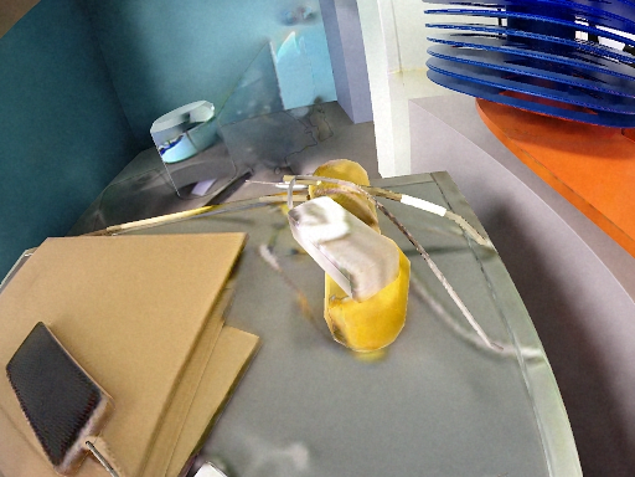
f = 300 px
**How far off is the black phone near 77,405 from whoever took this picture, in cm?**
Approx. 13.4 centimeters.

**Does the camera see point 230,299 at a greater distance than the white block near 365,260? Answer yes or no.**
Yes.

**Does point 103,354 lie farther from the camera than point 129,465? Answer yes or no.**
Yes.

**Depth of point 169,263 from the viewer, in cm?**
Approx. 25.1 centimeters.

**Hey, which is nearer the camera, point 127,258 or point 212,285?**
Point 212,285.

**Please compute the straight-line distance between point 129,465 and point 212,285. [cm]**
Approx. 14.6 centimeters.

